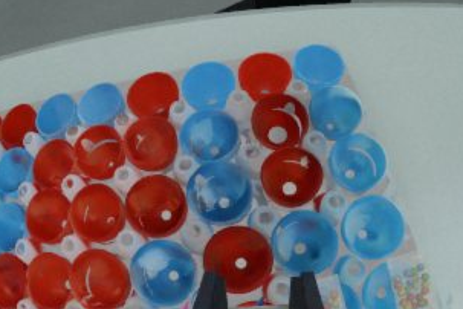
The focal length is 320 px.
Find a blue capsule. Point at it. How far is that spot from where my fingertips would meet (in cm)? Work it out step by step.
Where the fingertips would meet: pixel (259, 299), depth ≈ 9.4 cm
Blue capsule: pixel (197, 124), depth ≈ 17.1 cm
Forward = object depth − fingertip depth = 17.1 − 9.4 = 7.7 cm
Right of the fingertips ≈ -3.3 cm
Down from the fingertips ≈ -5.5 cm
Straight-line distance = √(forward² + right² + down²) = √(7.7² + (-3.3)² + (-5.5)²) = 10.0 cm
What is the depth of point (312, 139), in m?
0.169
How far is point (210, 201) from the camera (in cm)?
15.9
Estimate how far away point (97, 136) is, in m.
0.166
